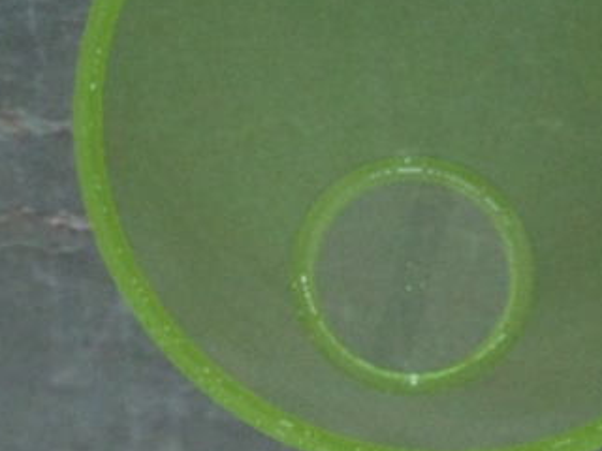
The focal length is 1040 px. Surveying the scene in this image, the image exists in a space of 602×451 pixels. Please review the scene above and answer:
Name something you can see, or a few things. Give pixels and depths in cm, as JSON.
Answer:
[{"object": "green clear cup", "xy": [414, 25], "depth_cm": 18.8}]

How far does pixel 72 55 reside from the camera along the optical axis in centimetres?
27.1

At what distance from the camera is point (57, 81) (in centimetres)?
27.0

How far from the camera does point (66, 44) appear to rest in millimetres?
272

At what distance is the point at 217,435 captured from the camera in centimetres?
25.0

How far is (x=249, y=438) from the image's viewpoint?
24.9cm
